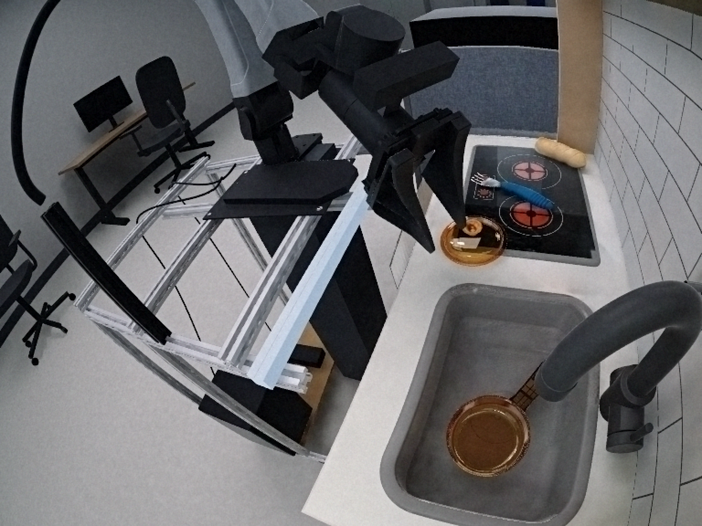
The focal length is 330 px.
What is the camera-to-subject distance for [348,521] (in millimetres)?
218

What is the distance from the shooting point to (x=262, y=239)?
63.7 cm

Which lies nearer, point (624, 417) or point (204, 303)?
point (624, 417)

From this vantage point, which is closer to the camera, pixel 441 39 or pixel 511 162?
pixel 511 162

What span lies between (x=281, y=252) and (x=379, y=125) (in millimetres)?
188

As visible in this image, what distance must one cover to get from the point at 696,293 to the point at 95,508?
1712mm

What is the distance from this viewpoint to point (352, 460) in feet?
0.84

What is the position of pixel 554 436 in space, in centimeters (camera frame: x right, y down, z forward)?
(20.9, 17.9, 26.5)

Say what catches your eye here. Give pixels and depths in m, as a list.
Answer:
- tap lever [631,441]: 0.159 m
- breadstick [559,152]: 0.456 m
- amber clear pot [471,439]: 0.294 m
- blue handled fork [542,202]: 0.397 m
- amber clear lid [485,247]: 0.367 m

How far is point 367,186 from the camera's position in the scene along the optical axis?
0.34m

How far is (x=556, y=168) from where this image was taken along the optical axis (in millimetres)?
458

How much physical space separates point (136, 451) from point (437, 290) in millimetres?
1341

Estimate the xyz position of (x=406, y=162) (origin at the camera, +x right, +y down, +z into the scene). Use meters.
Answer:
(0.044, -0.080, 0.254)

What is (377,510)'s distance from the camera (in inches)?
8.69

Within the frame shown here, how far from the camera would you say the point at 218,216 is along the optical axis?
48.5 centimetres

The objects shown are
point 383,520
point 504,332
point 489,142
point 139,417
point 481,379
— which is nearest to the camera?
point 383,520

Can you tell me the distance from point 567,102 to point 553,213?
0.22 metres

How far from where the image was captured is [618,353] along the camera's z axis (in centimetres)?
24.6
